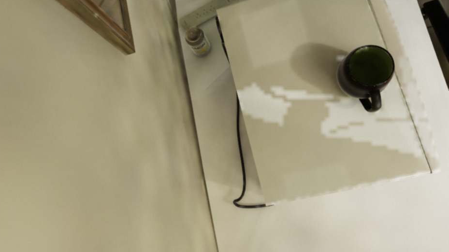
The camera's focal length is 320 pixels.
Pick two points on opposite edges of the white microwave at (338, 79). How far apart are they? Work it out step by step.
Physical size ≈ 39.9 cm
Endpoints: (236, 100), (411, 65)
Size in pixels = sqrt((411 - 236)^2 + (100 - 65)^2) = 178 px
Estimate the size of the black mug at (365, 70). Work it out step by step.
Physical size ≈ 11.2 cm
Endpoints: (355, 97), (375, 45)
Size in pixels = sqrt((375 - 355)^2 + (97 - 45)^2) = 56 px
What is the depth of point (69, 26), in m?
0.507
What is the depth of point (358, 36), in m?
0.753
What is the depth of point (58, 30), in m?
0.474
